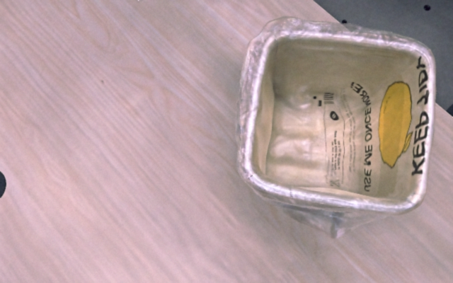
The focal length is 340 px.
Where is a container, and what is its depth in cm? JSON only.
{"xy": [342, 170], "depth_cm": 43.1}
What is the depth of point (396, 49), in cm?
31.6
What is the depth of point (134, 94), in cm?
49.1
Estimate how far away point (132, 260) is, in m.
0.448
